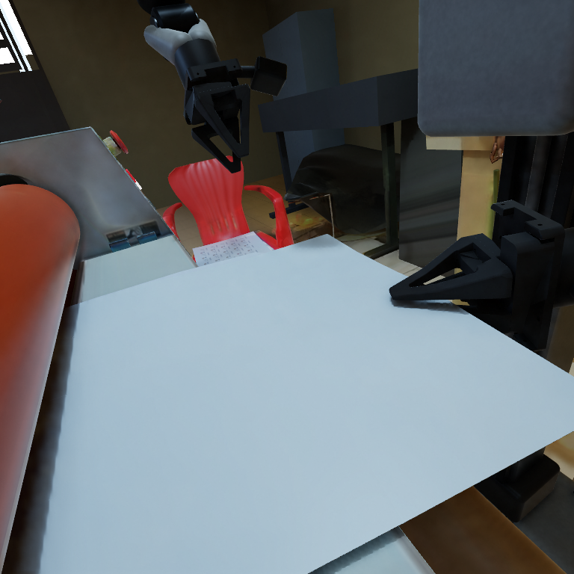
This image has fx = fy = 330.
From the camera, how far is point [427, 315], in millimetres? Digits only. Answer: 244
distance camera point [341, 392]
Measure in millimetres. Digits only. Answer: 198
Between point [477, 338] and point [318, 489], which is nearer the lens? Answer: point [318, 489]
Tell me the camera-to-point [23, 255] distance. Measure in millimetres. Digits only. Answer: 248
